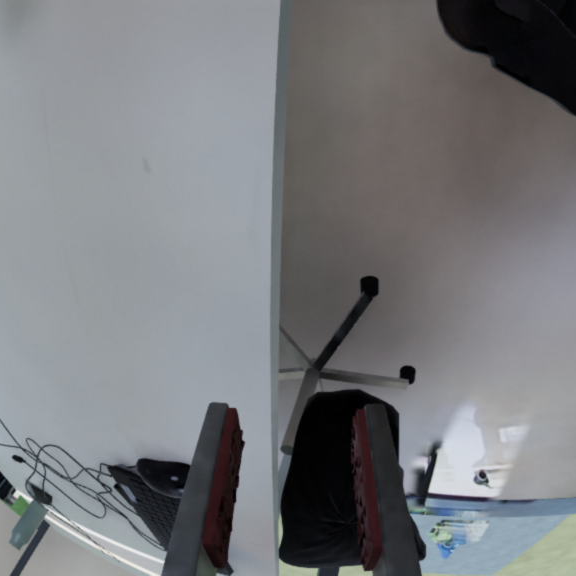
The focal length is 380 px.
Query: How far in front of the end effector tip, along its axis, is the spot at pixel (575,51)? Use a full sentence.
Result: For the fingertips to be even with the spot at pixel (575,51), the arm must advance 24.2 centimetres.
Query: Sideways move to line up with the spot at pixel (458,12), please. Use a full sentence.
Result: In the left-right direction, the spot at pixel (458,12) is displaced from the claw by 13.1 centimetres to the right.
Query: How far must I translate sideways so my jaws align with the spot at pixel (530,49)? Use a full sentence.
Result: Taken left-right from the claw, the spot at pixel (530,49) is located 19.5 centimetres to the right.
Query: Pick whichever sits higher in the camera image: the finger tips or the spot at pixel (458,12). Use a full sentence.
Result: The spot at pixel (458,12) is higher in the camera image.
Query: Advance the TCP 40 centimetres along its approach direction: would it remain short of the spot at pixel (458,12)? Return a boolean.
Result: false
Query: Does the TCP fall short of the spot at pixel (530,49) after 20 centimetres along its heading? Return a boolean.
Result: true
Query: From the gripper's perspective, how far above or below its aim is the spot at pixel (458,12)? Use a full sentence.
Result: Aligning the fingers with the spot at pixel (458,12), as seen in the wrist camera, takes a vertical move of 16.6 centimetres up.
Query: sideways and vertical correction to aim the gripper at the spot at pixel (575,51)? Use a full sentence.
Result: The sideways and vertical offset from the gripper's axis to the spot at pixel (575,51) is 24.2 centimetres to the right and 15.1 centimetres up.
